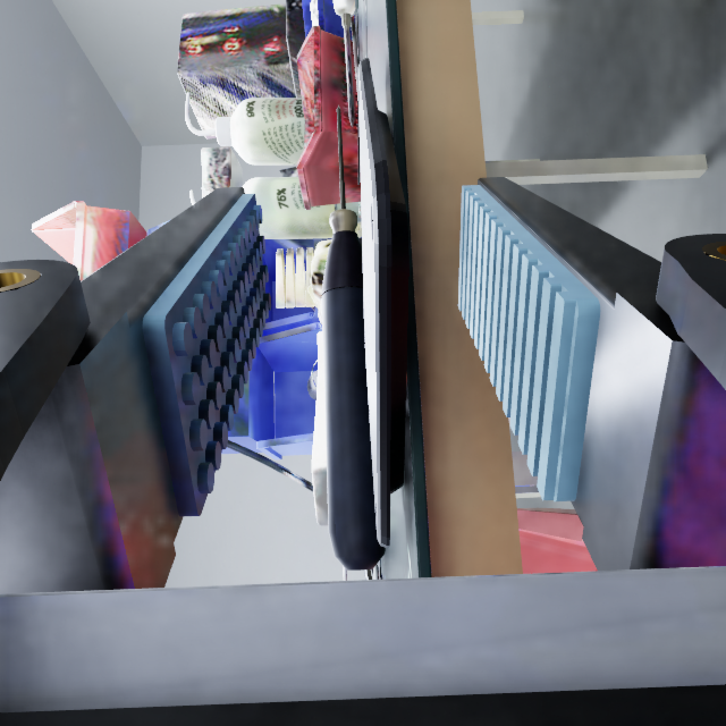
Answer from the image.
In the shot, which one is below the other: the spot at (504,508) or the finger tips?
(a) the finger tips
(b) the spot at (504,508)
b
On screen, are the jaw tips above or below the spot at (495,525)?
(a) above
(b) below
a
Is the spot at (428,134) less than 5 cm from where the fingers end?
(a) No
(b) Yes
a
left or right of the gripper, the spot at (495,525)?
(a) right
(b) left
a
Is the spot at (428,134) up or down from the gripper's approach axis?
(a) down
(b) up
b
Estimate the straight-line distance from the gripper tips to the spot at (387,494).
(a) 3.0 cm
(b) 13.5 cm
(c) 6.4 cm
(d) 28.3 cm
c
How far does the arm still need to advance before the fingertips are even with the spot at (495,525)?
1.0 cm
